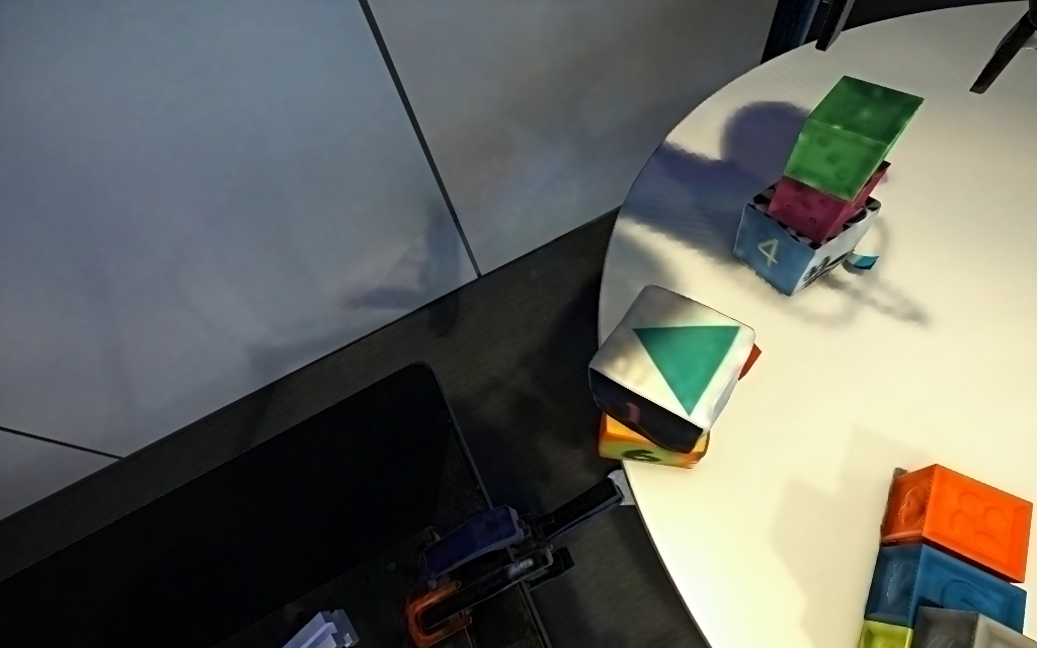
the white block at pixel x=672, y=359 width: 3.2 inches.
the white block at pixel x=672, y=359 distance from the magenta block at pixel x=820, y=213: 8.4 inches.
